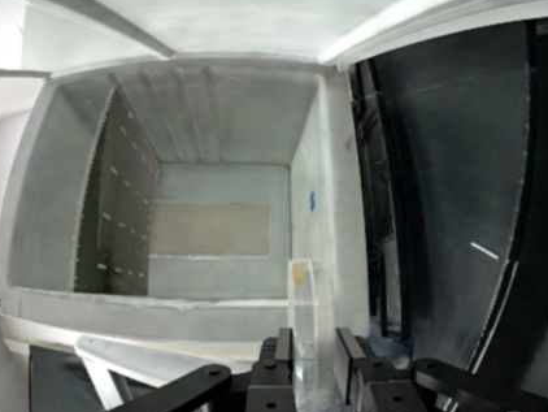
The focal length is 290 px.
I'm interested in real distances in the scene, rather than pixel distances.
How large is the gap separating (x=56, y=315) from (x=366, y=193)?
37.5 cm

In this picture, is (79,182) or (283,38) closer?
(283,38)

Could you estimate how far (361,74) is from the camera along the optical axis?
34.3 cm

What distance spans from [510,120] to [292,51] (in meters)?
0.217

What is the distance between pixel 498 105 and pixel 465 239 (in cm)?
9.8

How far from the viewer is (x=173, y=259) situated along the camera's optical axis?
50.4 centimetres

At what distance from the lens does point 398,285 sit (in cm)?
23.2

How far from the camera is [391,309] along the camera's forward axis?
0.238 meters

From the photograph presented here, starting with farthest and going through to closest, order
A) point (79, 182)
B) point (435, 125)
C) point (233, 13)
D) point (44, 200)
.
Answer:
point (79, 182) > point (44, 200) > point (435, 125) > point (233, 13)

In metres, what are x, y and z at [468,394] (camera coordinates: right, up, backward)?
(0.055, -0.053, -0.056)

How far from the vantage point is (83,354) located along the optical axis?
26.8 centimetres

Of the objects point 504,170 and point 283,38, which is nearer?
point 504,170

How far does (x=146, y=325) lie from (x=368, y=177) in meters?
0.292

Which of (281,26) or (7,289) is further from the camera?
(7,289)

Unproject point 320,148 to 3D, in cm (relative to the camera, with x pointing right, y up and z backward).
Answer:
(5.3, 6.7, -33.2)

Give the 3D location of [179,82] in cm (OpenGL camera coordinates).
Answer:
(-12.6, 16.5, -34.8)

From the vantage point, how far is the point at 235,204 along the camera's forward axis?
0.547 meters

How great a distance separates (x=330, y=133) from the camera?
305 millimetres

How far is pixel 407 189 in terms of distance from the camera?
0.885 ft

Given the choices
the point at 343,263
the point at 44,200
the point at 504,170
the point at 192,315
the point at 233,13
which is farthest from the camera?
the point at 44,200

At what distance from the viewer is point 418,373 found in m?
0.074

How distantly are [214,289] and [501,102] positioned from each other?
0.488m

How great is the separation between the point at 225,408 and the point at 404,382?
5.6 cm
